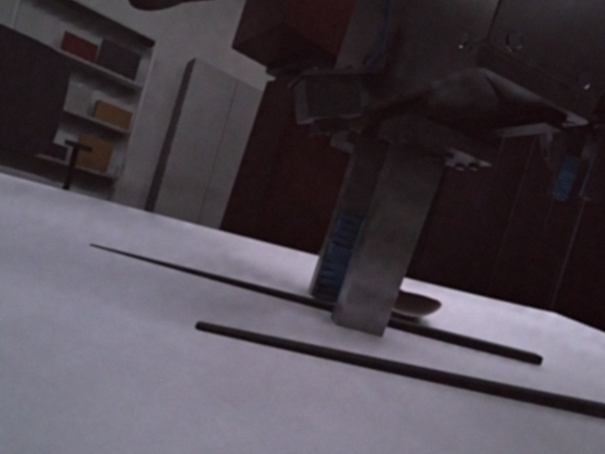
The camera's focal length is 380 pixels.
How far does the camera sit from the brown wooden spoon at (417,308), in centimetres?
20.9 cm
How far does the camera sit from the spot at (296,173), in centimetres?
52.4 cm
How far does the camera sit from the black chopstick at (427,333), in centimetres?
19.2 cm
